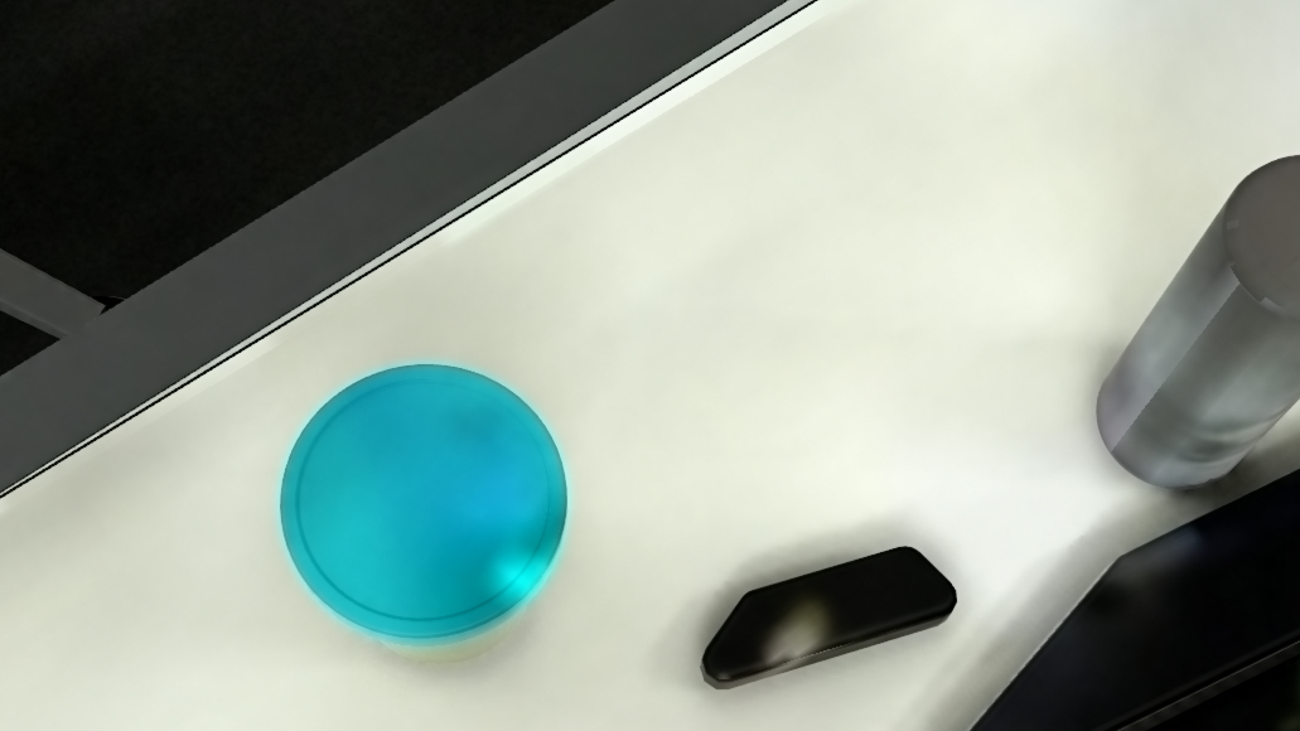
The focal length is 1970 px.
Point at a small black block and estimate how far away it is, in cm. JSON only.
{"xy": [836, 603], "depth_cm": 54.3}
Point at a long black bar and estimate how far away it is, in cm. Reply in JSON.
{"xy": [1180, 628], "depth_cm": 53.4}
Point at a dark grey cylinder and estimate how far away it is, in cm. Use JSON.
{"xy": [1243, 304], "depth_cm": 46.3}
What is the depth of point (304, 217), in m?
0.782
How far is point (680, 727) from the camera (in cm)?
54.7
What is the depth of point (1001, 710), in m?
0.526
